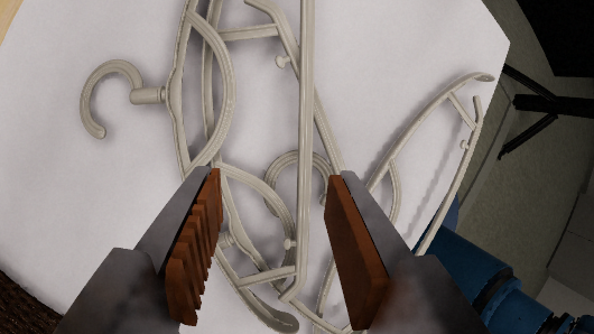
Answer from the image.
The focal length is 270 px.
Robot, how far forward along the gripper's pointing direction is point 93,50 from your fingertips?
A: 8.4 cm
B: 13.6 cm
C: 22.1 cm
B
How far should the end effector advance along its axis to be level with point 362,7?
A: 18.9 cm
B: 9.8 cm
C: 2.7 cm
D: 5.1 cm
A
Point 93,50 is the target. How far do I shift sideways and vertically to align?
A: right: 15.2 cm / down: 5.5 cm
B: right: 15.2 cm / up: 5.5 cm
C: left: 15.2 cm / down: 5.5 cm
D: left: 15.2 cm / up: 5.5 cm
D
Exercise: find the lateral displacement from the fingertips to point 362,7.
A: left: 8.0 cm
B: right: 8.0 cm
B
